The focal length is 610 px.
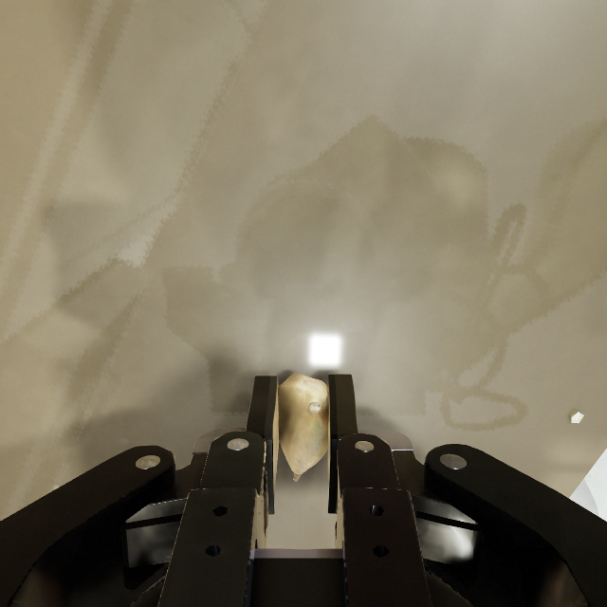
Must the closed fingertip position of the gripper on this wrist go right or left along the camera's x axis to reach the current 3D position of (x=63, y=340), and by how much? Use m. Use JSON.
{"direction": "left", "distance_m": 0.072}

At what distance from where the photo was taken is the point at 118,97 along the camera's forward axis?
0.161 meters

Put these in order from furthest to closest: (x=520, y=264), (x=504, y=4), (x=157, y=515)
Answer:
(x=520, y=264) > (x=504, y=4) > (x=157, y=515)

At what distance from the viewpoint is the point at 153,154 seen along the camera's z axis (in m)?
0.165

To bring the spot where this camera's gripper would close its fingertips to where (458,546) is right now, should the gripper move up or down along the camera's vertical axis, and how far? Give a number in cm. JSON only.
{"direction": "down", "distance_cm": 1.9}

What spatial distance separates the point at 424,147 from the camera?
0.538 feet

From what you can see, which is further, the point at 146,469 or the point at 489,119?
the point at 489,119

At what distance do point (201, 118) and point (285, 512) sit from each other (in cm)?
12.6

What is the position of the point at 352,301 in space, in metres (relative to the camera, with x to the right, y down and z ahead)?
(0.014, -0.001, 0.177)

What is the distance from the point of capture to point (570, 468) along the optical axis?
194 mm

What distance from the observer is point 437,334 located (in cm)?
18.0

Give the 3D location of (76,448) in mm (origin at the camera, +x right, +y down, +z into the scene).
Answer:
(-72, 46, 192)

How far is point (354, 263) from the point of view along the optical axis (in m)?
0.174

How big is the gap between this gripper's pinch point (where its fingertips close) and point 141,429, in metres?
0.053

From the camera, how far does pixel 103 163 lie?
16.6 cm

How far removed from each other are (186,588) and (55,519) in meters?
0.035

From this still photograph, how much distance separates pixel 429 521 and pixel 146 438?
10.1cm

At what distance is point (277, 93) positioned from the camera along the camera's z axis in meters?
0.160

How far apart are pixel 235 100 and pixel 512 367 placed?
0.367 feet

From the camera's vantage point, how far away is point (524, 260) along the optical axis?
17.3 cm

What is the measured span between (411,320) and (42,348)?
0.111m

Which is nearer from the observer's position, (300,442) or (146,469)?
(146,469)

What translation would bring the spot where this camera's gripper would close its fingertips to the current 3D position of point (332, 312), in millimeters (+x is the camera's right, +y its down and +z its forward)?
(9, -28, 1)

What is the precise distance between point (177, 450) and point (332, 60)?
12.5 centimetres

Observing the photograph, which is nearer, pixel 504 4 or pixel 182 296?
pixel 504 4

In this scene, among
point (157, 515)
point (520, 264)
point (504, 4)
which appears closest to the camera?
point (157, 515)

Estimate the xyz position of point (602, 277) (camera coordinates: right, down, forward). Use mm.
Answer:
(86, -8, 175)
